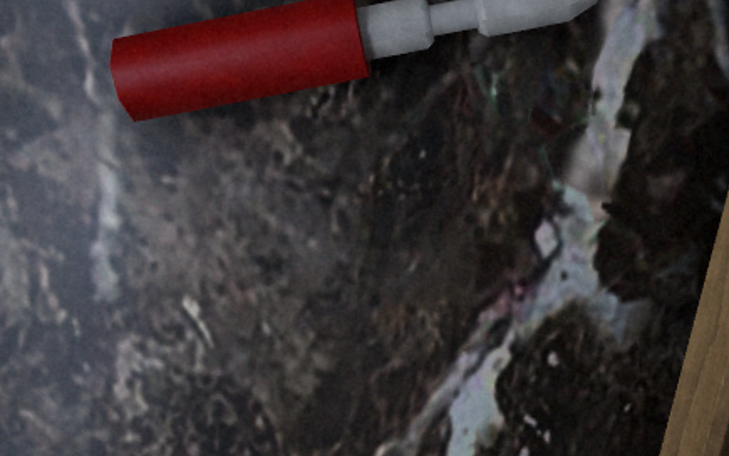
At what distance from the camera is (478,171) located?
131 mm

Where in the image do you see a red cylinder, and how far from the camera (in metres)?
(270, 59), 0.116 metres

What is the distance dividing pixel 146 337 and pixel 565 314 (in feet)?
0.243

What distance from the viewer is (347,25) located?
11.4 cm

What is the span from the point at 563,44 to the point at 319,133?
0.043 m

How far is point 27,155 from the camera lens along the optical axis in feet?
0.445

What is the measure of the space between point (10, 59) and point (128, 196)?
30mm

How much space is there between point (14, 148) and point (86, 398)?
0.046 m

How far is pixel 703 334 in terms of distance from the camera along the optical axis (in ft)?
0.364

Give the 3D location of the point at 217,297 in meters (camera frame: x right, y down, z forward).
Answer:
(-0.026, 0.012, 0.139)

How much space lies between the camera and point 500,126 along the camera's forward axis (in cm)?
12.9

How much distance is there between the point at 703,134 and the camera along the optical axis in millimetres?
127

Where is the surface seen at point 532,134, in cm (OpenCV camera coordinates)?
(2.8, -1.6, 12.9)

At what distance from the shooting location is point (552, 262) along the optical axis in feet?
0.439

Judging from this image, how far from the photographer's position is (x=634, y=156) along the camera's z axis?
129 mm
